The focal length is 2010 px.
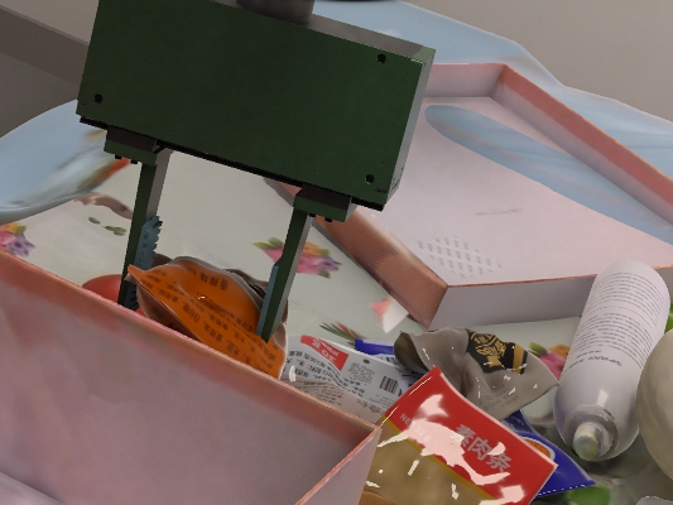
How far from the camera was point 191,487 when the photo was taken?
945 millimetres

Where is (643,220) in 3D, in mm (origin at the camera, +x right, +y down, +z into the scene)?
(226, -24, 1480)

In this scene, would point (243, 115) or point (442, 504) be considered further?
point (442, 504)

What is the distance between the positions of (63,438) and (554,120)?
2.328 ft

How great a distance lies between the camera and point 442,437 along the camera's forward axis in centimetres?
103.1

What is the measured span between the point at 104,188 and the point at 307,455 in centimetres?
44.4

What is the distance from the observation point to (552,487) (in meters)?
1.06

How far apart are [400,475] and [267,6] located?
0.25 m

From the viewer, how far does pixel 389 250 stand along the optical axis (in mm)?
1279

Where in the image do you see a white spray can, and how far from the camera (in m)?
(594, 418), 1.111 m

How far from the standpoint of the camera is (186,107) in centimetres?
94.1

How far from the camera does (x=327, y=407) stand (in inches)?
35.47

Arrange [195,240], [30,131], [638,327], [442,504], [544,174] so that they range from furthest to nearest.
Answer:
1. [544,174]
2. [30,131]
3. [195,240]
4. [638,327]
5. [442,504]

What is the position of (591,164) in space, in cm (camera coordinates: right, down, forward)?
(19.6, -6.8, 154.8)

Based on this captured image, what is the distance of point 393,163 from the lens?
928mm

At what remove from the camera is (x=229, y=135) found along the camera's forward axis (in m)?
0.94

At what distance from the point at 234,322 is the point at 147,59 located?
0.13 metres

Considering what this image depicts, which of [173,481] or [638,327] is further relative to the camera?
[638,327]
